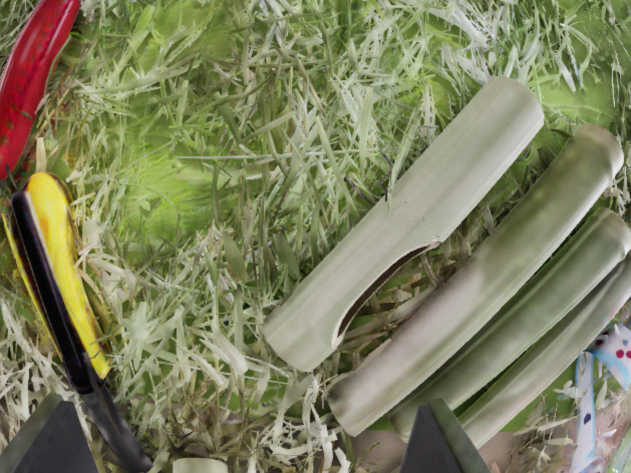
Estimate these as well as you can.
<question>How would you describe where pixel <262, 216> is, relative to the fingers, on all three gripper axes in centimeters? Roughly is fine. Format: JSON Positive means right and down and forward.</question>
<answer>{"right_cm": 0, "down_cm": -3, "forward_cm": 11}</answer>
<question>Which is the closer one to the gripper tips, pixel <544, 358> or the pale green bamboo tube located at <301, 341>? Format: JSON</question>
<answer>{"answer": "pale green bamboo tube located at <301, 341>"}</answer>
